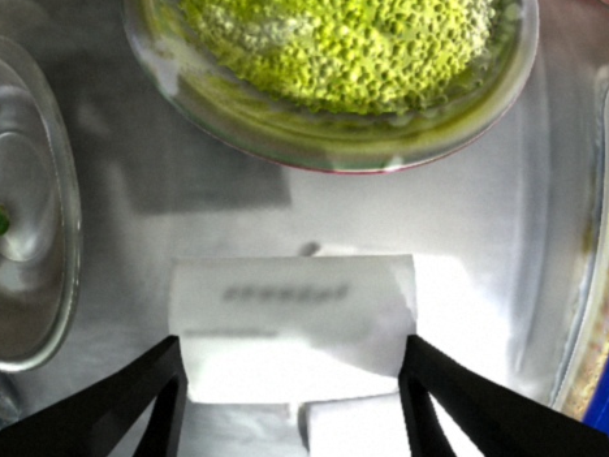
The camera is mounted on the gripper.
Q: Quick check: how far is the surface at (302, 228) from the surface at (348, 30)?
A: Roughly 0.096 m.
Q: please estimate depth for the surface at (302, 228)
A: Roughly 0.168 m.
Q: What depth does the camera see the surface at (460, 418) at?
A: Roughly 0.063 m.
Q: Nearer to camera: the surface at (86, 57), or the surface at (522, 297)?
A: The surface at (86, 57).
Q: Checking: how far is the surface at (86, 57) from the surface at (99, 54)?
A: Roughly 0.009 m.
Q: Looking at this photo, what's the depth of the surface at (348, 30)?
A: Roughly 0.109 m.
Q: What's the depth of the surface at (99, 54) in this frame?
A: Roughly 0.142 m.
